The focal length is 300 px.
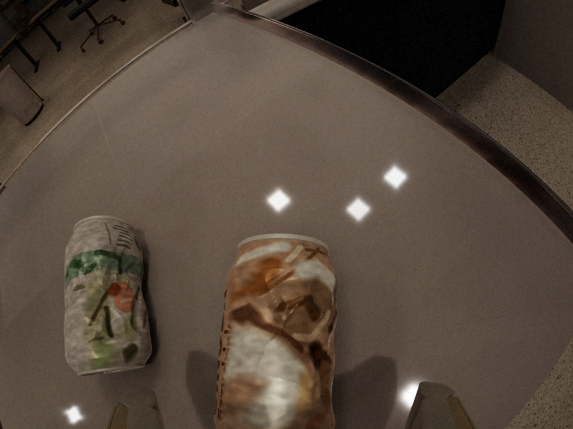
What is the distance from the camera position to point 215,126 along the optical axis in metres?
0.278

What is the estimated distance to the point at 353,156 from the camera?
23.1 centimetres

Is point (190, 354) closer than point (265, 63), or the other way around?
point (190, 354)

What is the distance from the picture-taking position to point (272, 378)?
0.118 meters

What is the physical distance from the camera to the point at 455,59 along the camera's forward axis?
1.123 meters

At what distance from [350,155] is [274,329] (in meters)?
0.152

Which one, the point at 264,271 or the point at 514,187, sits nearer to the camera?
the point at 264,271

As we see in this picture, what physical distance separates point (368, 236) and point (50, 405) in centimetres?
32.7

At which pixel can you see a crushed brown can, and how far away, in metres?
[290,298], 0.138 metres

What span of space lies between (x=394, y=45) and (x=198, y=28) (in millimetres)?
673

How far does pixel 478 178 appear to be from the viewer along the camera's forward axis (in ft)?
0.655

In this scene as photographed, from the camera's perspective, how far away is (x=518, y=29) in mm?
1036

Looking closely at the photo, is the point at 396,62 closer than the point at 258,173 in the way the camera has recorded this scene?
No

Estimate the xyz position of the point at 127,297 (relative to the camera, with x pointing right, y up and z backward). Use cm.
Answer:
(-10.7, -5.7, -17.6)

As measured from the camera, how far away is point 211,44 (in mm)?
358

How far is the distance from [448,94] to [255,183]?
55.96 inches

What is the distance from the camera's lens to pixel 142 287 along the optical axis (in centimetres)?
21.7

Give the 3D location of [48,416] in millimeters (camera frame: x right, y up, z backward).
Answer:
(-225, -200, -174)
